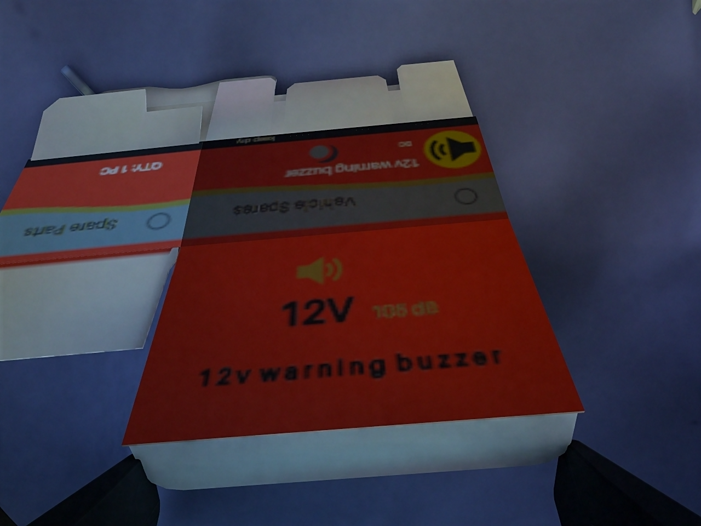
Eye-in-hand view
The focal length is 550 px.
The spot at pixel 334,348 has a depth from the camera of 11 cm.
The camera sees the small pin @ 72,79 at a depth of 19 cm.
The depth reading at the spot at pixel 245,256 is 13 cm.
